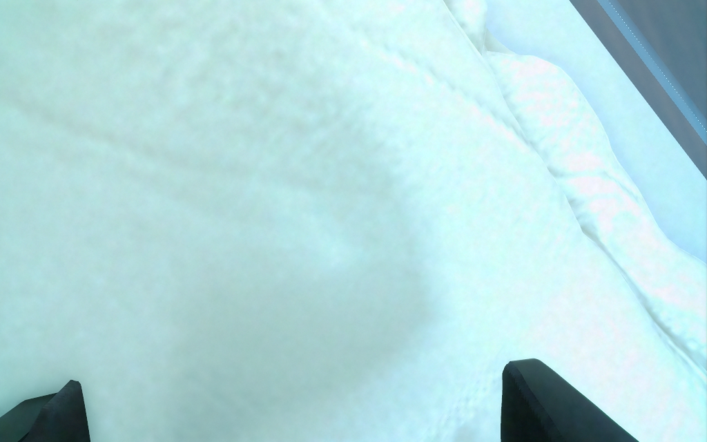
1. Could you figure out which of point x=172, y=217 and point x=423, y=380 is farther away?
Point x=423, y=380.
2. Guess how far point x=27, y=75 is from the lens. Round it.
7 centimetres.
3. Which one is less deep in the scene, point x=30, y=334 or point x=549, y=120?
Point x=30, y=334.
4. How far are point x=549, y=120 and point x=423, y=380 from each other? Round it.
5 centimetres.
5. How far is point x=172, y=217 from point x=331, y=155? Round it.
2 centimetres.
6. Depth of point x=254, y=72 from the viewer? Round it.
8 centimetres.
7. i need the depth for point x=331, y=155
Round it.
9 centimetres.
